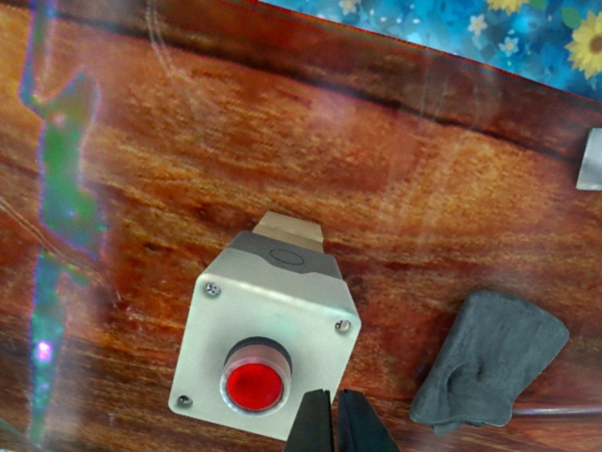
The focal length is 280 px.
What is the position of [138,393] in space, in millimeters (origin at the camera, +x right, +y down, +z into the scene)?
(-209, 215, 363)

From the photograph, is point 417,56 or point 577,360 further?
point 577,360

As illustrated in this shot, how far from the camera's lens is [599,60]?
27.7 cm

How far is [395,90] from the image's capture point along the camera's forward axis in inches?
11.18

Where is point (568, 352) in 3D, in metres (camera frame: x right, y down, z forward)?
(0.329, 0.156, 0.347)

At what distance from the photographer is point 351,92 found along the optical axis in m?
0.285

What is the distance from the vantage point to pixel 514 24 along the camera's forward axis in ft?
0.889

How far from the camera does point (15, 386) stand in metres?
0.362

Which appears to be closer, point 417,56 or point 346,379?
point 417,56

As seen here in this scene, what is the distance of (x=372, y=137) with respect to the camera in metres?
0.294

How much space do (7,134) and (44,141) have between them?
0.127ft

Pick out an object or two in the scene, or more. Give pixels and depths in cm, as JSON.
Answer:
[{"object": "beige block", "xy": [271, 217], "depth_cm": 27.9}, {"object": "dark grey pouch", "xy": [515, 339], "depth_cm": 31.9}]

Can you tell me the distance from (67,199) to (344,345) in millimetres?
343

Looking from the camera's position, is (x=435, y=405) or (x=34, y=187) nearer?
(x=34, y=187)

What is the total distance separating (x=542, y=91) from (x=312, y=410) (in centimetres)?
36.5

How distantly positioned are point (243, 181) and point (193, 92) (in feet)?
0.328

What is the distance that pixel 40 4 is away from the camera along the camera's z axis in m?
0.269

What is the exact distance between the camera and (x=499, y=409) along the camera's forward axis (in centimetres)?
34.0
